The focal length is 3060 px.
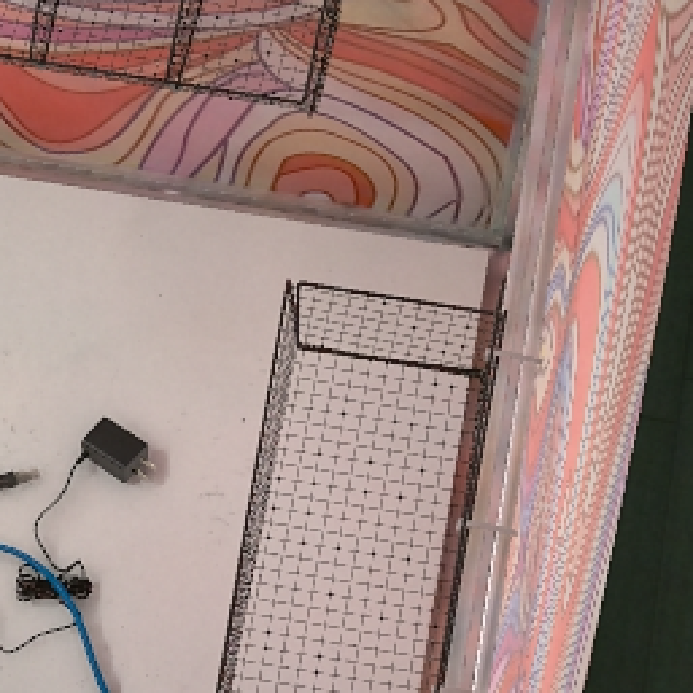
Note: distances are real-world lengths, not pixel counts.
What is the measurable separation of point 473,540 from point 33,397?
690mm

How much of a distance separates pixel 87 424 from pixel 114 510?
0.301 feet

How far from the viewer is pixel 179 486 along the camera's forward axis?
2.654m

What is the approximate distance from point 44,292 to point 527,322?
0.666 meters

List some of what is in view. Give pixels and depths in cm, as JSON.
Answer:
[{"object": "wire basket", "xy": [454, 602], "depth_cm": 208.7}, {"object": "black power adapter", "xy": [109, 435], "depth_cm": 264.8}]

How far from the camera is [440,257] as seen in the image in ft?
9.224

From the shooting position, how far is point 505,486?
214.2 centimetres

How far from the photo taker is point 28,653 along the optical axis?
8.371 ft

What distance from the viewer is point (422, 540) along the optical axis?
2.640 metres

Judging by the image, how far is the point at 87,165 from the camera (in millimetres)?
2906

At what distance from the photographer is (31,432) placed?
2.674 metres

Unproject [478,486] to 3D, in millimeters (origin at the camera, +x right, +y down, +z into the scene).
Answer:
(92, 98, 2140)

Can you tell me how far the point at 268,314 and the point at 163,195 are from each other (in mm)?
173

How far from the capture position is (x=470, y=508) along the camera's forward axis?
2.130 m

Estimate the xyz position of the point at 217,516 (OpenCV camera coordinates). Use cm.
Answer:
(-11.2, 14.7, 264.0)
